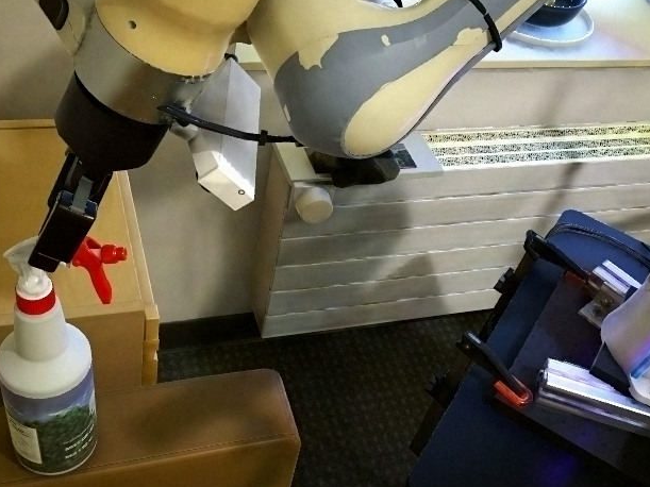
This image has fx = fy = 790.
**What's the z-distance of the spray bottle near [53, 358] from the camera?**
about 0.72 m

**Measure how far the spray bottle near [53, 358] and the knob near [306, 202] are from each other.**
about 0.72 m

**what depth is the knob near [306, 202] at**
about 1.39 m

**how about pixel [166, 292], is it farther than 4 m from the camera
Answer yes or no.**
no

